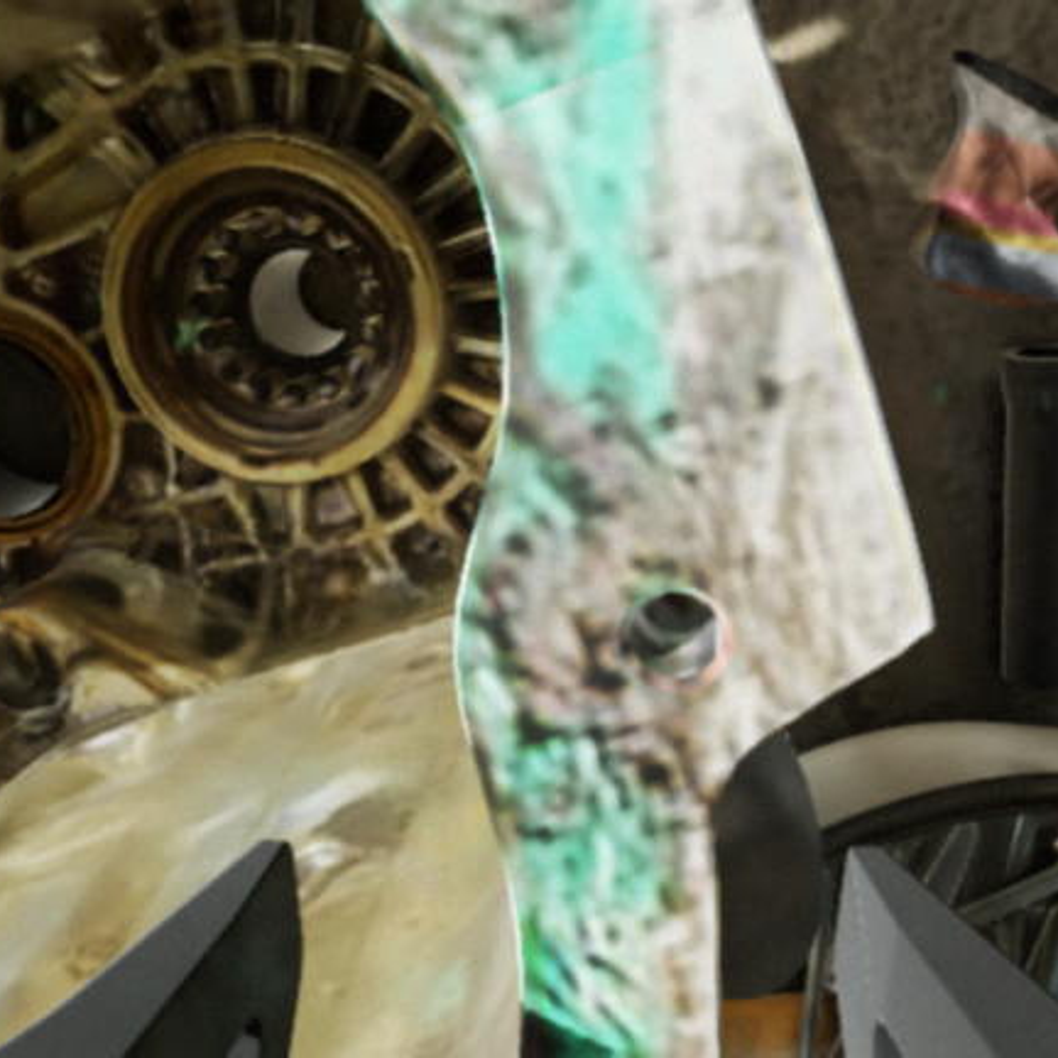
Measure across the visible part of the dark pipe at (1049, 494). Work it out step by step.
Real size ≈ 14.0 cm
Edge pixels: (1049, 345), (1049, 690)
Size in pixels = 690 - 345 = 345 px
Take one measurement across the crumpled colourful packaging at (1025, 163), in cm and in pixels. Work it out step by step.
Real size ≈ 8.6 cm
Edge pixels: (992, 303), (1044, 86)
Size in pixels = sqrt((1044 - 992)^2 + (303 - 86)^2) = 223 px
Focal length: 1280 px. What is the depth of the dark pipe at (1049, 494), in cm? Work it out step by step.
Depth = focal length * real size / size in pixels = 1280 * 14.0 / 345 = 51.9 cm
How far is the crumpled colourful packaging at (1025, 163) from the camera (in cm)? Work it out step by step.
Depth = focal length * real size / size in pixels = 1280 * 8.6 / 223 = 49.4 cm
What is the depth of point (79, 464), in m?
0.442
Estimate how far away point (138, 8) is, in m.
0.389
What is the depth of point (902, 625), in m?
0.090
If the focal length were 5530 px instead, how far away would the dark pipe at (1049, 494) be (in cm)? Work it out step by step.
Depth = focal length * real size / size in pixels = 5530 * 14.0 / 345 = 224.4 cm
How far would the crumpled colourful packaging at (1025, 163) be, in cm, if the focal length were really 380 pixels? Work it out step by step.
Depth = focal length * real size / size in pixels = 380 * 8.6 / 223 = 14.7 cm
